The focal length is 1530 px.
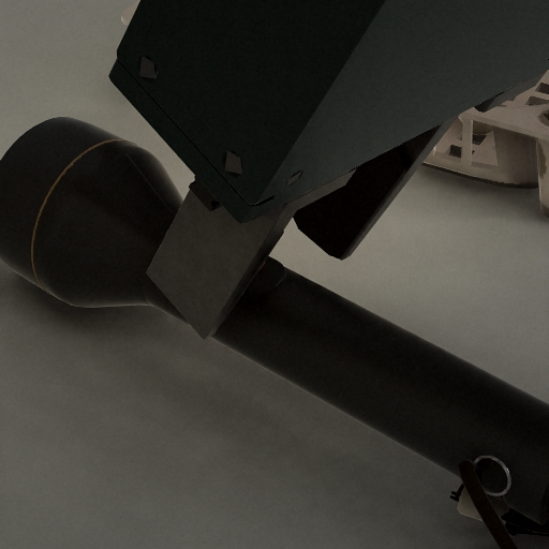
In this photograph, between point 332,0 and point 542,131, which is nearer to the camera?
point 332,0

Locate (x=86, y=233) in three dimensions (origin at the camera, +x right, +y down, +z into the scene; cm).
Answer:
(-5.2, -1.1, 42.5)

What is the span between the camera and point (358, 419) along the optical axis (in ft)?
1.295

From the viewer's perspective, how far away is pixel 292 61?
27.8cm

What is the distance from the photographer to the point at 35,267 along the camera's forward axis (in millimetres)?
435

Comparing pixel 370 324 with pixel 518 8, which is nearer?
pixel 518 8

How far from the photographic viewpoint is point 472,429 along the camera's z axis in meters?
0.371

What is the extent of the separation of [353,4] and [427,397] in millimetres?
139

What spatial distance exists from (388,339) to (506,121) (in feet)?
0.474

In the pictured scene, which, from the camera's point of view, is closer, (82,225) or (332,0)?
(332,0)

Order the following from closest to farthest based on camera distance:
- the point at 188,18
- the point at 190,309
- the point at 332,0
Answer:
the point at 332,0, the point at 188,18, the point at 190,309

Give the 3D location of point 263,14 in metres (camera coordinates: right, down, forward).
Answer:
(-0.002, -0.047, 0.279)

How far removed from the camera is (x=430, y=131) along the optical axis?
0.396 m

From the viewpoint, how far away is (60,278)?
43.2cm

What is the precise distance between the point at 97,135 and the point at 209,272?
0.080 meters

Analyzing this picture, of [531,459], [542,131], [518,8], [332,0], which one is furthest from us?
[542,131]

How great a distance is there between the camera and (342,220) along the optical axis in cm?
42.4

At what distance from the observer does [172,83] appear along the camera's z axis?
30.2cm

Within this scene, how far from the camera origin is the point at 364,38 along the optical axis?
0.267 m

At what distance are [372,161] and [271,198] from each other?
0.359 ft

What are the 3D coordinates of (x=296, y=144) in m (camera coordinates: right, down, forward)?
(0.004, -0.024, 0.287)

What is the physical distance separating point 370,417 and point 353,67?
5.35 inches

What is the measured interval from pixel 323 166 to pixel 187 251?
0.082 metres
